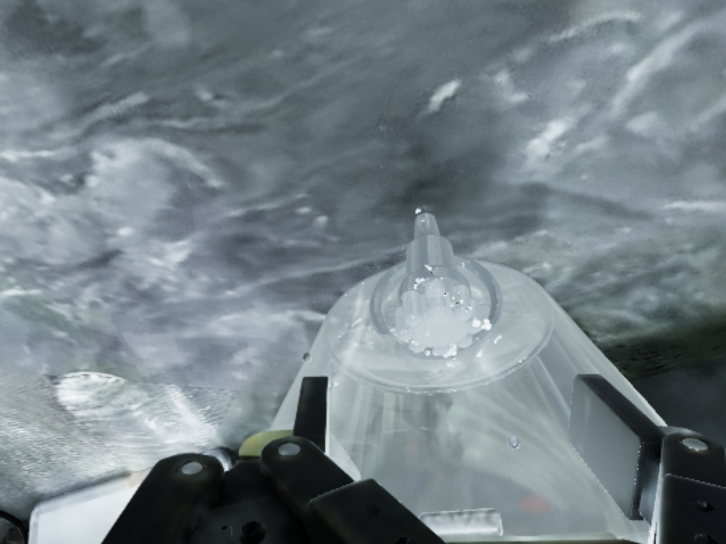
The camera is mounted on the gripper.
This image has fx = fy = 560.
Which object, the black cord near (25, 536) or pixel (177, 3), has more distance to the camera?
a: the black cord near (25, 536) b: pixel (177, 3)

a

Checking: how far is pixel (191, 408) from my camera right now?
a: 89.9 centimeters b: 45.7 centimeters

b

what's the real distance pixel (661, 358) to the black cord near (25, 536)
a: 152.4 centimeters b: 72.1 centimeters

b

